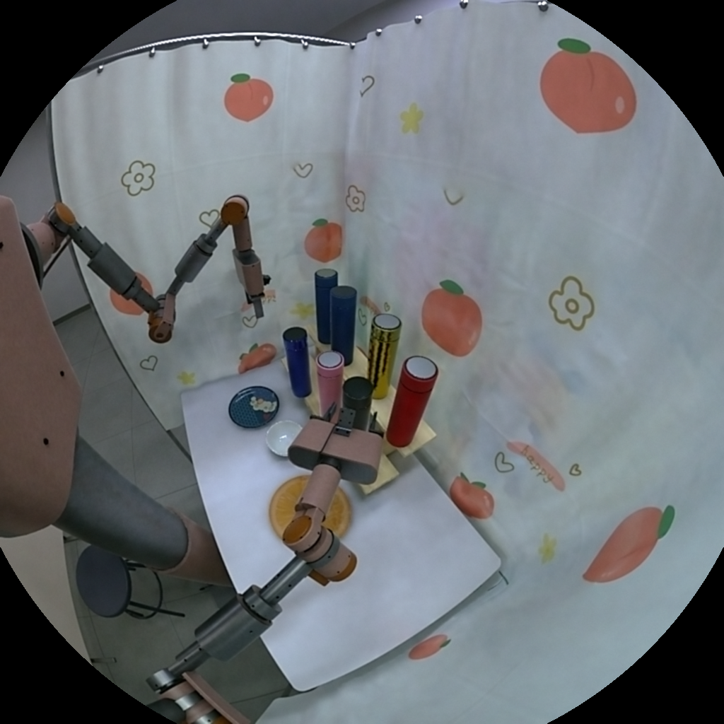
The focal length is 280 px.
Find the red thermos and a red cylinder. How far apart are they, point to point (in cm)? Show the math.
Red thermos: pixel (416, 404), depth ≈ 49.0 cm
Red cylinder: pixel (418, 368), depth ≈ 46.9 cm
Gap in the image plane ≈ 6.4 cm
Depth gap = 49.0 - 46.9 = 2.1 cm
Total distance = √(gap in the image plane² + depth gap²) = √(6.4² + 2.1²) = 6.7 cm
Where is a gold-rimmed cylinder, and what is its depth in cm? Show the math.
Pixel: (383, 322)
Edges: (371, 328), (401, 328)
Size in the image = 401 - 371 = 30 px
Real size ≈ 6.1 cm
Depth = focal length × real size / size in the image = 280 × 6.1 / 30 = 56.9 cm
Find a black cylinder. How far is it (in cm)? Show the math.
Pixel: (357, 392)
Edges: (358, 376), (358, 409)
Size in the image = 409 - 376 = 33 px
Real size ≈ 7.0 cm
Depth = focal length × real size / size in the image = 280 × 7.0 / 33 = 59.4 cm
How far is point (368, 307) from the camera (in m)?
0.80
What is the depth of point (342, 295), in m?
0.64
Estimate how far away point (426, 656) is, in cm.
32.9
